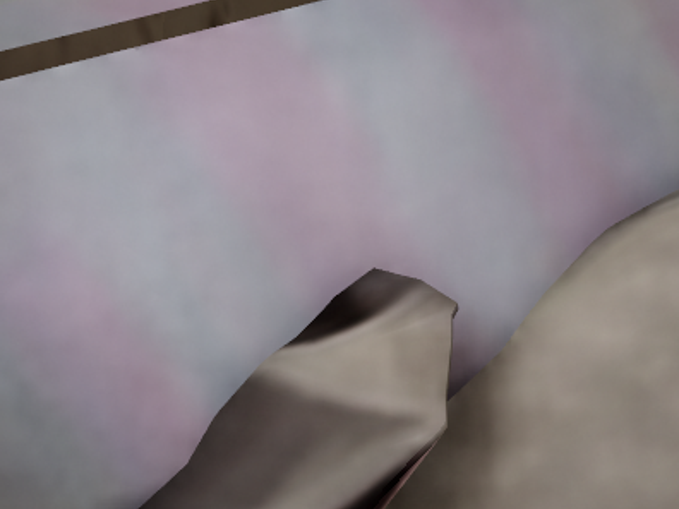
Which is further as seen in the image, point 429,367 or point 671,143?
point 671,143

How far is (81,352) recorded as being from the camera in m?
0.354

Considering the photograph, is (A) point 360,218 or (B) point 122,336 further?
(A) point 360,218

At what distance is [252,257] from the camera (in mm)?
372

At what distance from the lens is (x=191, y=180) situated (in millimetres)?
369

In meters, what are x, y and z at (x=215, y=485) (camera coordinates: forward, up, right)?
(0.357, -0.020, -0.011)

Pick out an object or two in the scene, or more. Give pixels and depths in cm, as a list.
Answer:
- narrow folded cloth (333, 415): 36.1 cm

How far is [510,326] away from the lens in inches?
15.43

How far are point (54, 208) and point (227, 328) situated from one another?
21mm

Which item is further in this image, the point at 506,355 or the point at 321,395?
the point at 506,355

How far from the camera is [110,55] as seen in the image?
1.216 feet

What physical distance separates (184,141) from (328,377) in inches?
1.01

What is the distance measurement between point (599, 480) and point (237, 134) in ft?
0.152

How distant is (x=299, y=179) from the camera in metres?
0.378

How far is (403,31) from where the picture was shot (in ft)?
1.297

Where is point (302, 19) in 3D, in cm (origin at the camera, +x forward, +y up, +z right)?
(38.8, 2.3, -0.4)

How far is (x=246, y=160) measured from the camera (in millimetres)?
374
